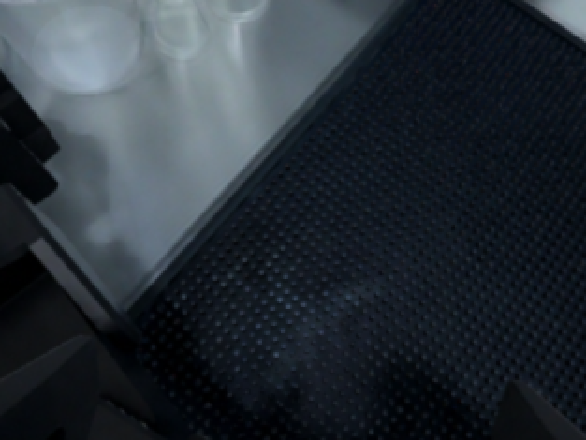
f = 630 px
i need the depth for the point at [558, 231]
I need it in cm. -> 38.6 centimeters
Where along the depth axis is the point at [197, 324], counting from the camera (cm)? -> 36.6 centimeters
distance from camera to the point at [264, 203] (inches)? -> 15.4 inches
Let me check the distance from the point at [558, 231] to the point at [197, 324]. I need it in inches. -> 9.0 inches
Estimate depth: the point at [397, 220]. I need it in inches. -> 15.0 inches
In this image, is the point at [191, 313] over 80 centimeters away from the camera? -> no
